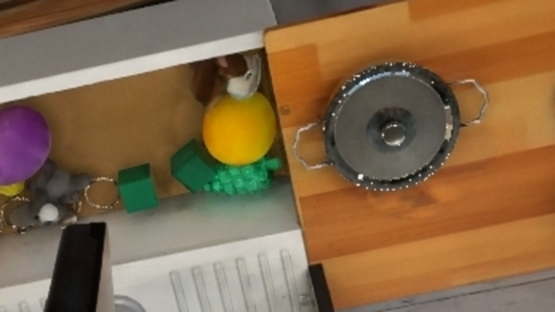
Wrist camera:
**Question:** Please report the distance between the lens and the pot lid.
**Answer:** approx. 682 millimetres

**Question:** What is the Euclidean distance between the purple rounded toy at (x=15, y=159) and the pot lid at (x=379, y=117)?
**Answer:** approx. 290 millimetres

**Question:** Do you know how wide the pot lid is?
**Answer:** approx. 99 millimetres

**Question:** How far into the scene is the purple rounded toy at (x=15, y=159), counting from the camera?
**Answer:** approx. 762 millimetres

